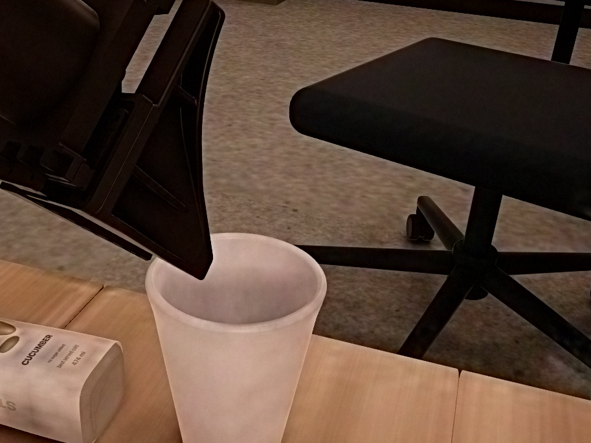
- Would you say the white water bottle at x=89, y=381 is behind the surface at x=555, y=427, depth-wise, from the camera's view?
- no
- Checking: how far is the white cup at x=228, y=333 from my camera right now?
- about 36.7cm
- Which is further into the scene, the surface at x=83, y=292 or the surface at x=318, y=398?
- the surface at x=83, y=292
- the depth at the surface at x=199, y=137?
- about 30.3cm
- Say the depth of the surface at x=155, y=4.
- about 27.8cm
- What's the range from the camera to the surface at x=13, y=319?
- about 57.3cm
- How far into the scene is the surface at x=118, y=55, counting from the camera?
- about 27.0cm
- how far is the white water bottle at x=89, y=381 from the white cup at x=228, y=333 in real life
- about 12.4cm
